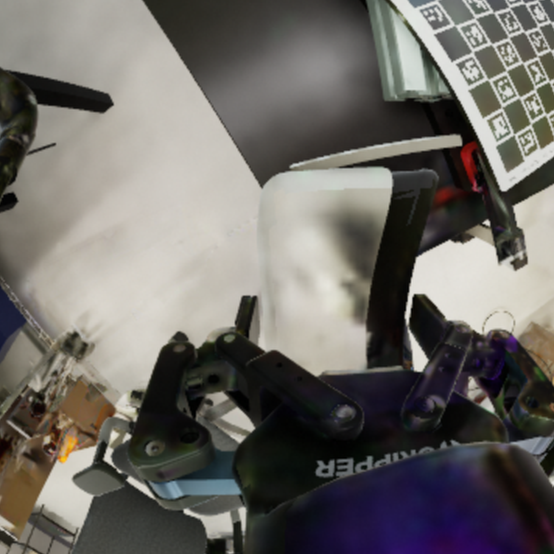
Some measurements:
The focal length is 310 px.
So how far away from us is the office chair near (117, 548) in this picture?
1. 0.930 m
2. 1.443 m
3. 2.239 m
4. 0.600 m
4
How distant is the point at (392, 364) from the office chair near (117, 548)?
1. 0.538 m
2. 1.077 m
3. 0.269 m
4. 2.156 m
2
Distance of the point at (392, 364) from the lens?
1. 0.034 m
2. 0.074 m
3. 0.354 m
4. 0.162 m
4
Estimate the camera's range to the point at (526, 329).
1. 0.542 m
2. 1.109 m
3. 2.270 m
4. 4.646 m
2
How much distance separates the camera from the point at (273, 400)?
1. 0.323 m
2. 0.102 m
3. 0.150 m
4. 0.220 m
2
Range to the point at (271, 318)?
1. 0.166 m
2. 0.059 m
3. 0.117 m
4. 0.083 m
1
